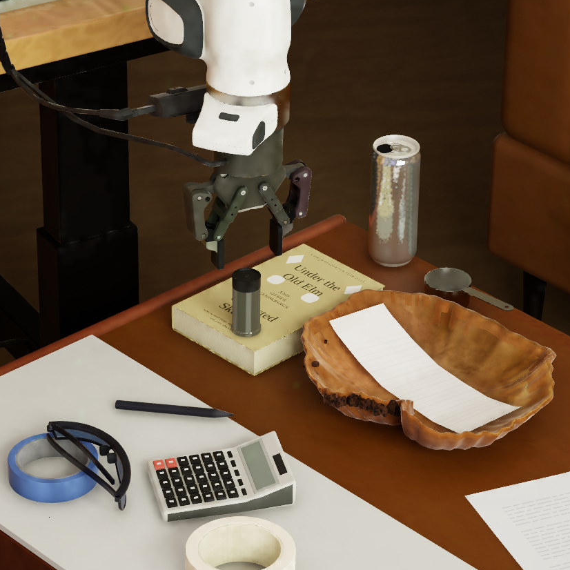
Query: How far back from the lens is the cream masking tape roll seen at [219, 537]? I need it in meters. No need to be exact. Return JSON.
Result: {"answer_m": 2.5}
Query: How long would a straight line from point [563, 548] to the grey calculator seen at [177, 489] be? I need it in meters. No need to be exact. Return JSON.
Result: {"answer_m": 0.4}
Query: How much distance separates the camera from the silver can seen at [399, 229]? I need it in meters. No need to be exact. Return JSON.
Result: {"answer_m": 3.1}
